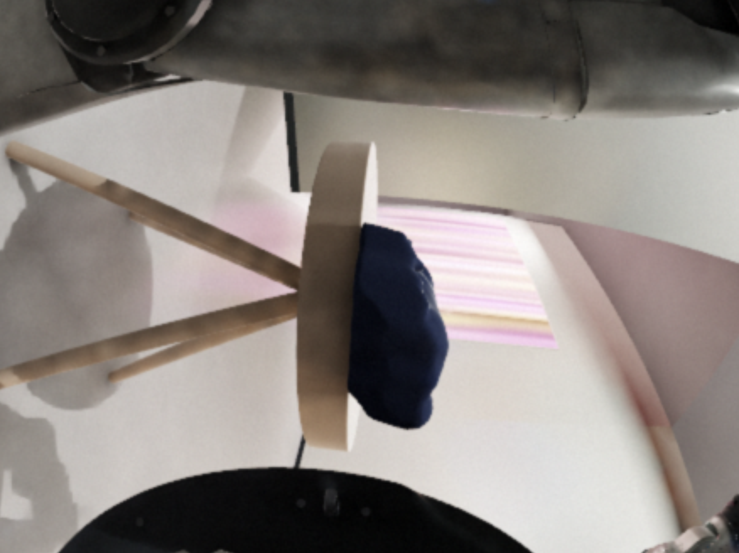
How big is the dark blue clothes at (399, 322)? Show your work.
Real size ≈ 12.5 cm
Edge pixels: (394, 426), (405, 236)
Size in the image = √((405 − 394)² + (426 − 236)²) = 190 px
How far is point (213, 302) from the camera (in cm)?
108.4
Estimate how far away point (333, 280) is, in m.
0.27
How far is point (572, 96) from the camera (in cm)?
12.3
